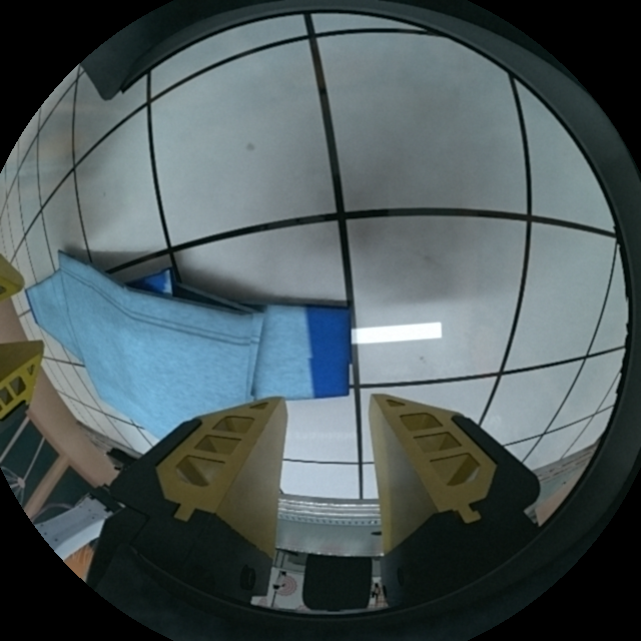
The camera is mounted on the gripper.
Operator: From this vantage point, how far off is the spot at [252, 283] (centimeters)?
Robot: I'd estimate 12.4cm.
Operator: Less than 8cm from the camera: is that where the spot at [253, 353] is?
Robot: No.
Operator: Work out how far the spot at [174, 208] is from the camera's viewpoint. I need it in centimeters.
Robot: Somewhere near 10.8cm.
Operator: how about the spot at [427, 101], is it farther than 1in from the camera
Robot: Yes.
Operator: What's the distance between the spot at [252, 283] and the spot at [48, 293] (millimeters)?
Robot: Around 292mm, point to point.
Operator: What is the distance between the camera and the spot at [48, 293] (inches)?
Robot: Somewhere near 6.2in.
